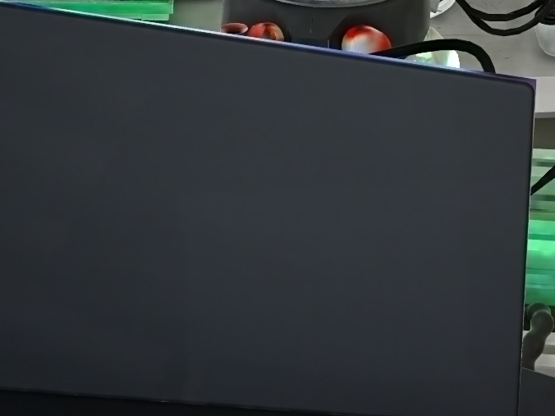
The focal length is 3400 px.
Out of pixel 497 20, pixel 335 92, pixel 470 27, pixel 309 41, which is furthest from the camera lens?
pixel 470 27

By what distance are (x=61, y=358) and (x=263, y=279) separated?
4.53 inches

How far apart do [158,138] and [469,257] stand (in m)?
0.167

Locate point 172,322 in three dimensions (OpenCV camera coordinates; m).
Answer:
(-0.054, 0.058, 1.740)

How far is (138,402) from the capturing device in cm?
175.5

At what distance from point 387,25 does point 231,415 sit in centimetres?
28.7

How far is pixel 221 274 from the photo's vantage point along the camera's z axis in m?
1.729

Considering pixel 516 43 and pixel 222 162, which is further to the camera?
pixel 516 43

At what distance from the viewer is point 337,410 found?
5.710ft

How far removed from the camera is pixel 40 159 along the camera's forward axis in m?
1.726

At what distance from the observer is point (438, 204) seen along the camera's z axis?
1.704 metres

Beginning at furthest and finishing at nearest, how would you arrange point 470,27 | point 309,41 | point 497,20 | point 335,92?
point 470,27 → point 497,20 → point 309,41 → point 335,92

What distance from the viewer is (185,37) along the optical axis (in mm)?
1698

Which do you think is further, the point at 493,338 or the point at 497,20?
the point at 497,20

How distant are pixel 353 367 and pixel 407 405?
0.112 ft

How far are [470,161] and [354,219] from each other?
6.6 centimetres

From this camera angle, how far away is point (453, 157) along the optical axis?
1696 mm

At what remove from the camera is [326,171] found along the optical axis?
170.7cm

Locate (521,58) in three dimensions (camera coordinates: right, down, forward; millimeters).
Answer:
(183, -112, 2553)

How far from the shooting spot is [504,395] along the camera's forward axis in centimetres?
172.6

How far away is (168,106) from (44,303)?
0.125 metres

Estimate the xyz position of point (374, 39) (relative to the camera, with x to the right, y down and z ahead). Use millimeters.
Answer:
(54, -94, 1898)

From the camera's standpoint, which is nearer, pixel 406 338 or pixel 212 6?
pixel 406 338
